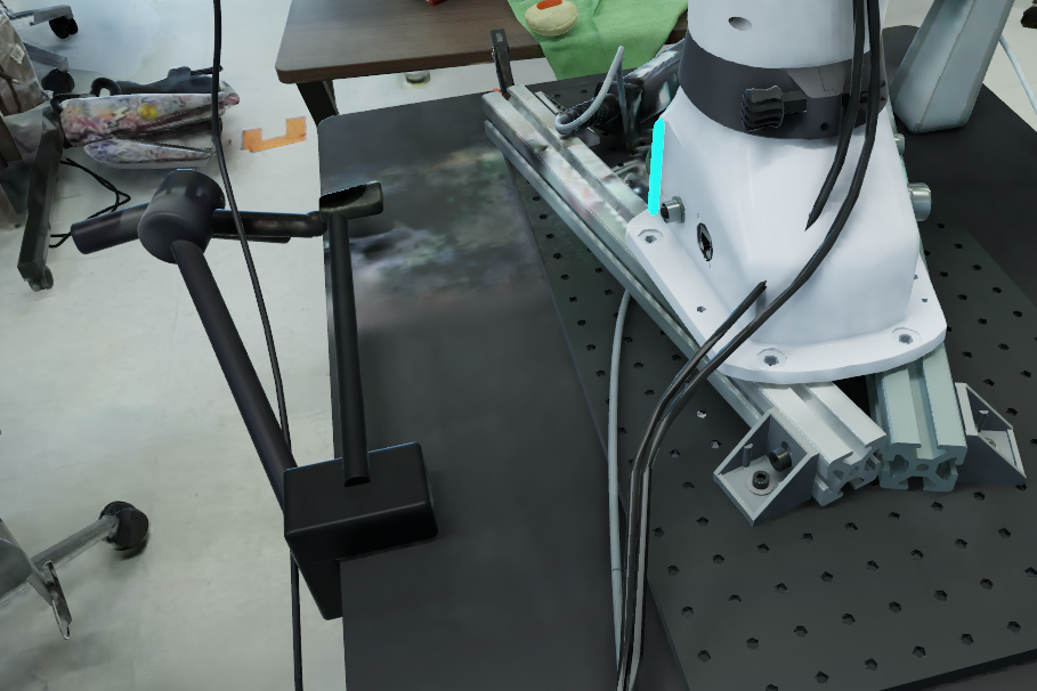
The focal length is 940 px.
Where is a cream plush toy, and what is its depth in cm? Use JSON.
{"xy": [562, 19], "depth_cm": 97.6}
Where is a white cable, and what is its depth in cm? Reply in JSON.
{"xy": [1031, 95], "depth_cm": 76.8}
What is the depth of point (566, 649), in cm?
48.2
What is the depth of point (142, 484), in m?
1.53
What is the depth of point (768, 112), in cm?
49.4
